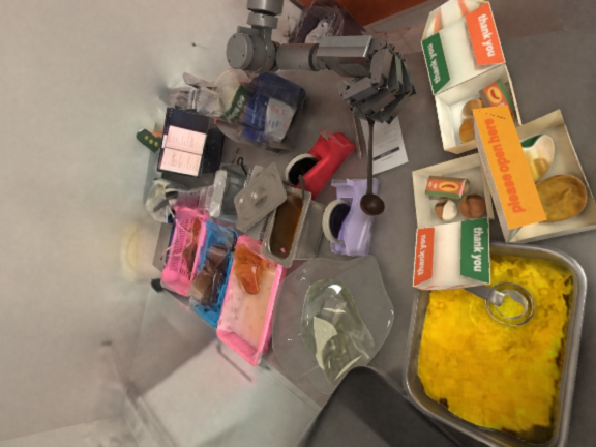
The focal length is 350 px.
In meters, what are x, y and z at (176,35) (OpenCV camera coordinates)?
(-0.492, -0.756, 1.374)

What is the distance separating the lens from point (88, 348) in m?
1.364

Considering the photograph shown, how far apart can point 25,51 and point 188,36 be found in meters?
0.599

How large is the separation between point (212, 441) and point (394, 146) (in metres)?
0.994

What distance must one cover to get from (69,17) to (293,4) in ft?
3.440

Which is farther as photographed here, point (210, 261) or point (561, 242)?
point (210, 261)

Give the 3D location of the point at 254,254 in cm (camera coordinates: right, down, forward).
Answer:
(-12.6, 8.5, 97.6)

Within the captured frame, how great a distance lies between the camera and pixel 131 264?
4.676 feet

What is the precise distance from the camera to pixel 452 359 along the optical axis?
0.607 meters

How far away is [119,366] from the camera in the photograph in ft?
4.836

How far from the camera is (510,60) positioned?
2.123ft

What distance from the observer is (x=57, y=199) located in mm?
1185

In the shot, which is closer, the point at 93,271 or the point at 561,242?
the point at 561,242

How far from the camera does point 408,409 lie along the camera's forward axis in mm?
613

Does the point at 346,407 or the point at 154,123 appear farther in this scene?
the point at 154,123

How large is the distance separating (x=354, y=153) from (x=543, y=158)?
365 millimetres

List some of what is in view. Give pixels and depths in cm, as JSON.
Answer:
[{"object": "ladle", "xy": [371, 200], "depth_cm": 68.1}, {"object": "food box", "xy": [468, 54], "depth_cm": 63.8}]

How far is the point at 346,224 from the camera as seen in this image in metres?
0.743
